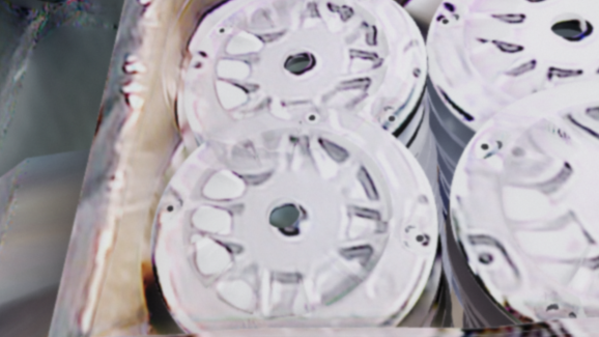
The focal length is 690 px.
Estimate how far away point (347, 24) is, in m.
0.395
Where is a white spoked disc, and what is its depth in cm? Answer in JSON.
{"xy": [364, 241], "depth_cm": 31.4}
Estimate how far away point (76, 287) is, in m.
0.315
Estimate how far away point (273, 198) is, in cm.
33.2
